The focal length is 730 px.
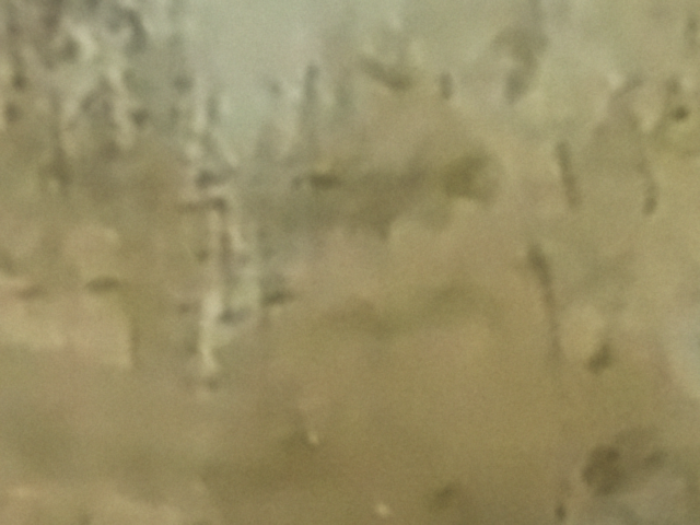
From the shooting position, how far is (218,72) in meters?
0.054

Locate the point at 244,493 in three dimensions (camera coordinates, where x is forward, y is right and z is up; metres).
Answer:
(0.060, -0.009, -0.019)

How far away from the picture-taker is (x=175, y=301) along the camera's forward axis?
2.24 inches

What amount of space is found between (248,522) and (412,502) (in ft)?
0.045

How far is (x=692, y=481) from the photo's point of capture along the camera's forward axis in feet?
0.201

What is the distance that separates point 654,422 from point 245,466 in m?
0.034

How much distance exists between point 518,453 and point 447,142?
26 millimetres

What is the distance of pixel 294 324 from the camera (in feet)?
0.189

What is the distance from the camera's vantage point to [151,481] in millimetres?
60

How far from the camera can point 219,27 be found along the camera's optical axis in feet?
0.174

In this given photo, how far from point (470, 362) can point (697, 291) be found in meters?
0.019

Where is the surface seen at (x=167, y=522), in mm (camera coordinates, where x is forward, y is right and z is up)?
(61, -15, -22)

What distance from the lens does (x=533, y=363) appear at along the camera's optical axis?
0.059m

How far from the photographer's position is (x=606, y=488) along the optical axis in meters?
0.061

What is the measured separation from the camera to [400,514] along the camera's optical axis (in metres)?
0.061

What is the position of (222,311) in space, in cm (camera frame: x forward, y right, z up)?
(5.7, -1.0, -0.4)
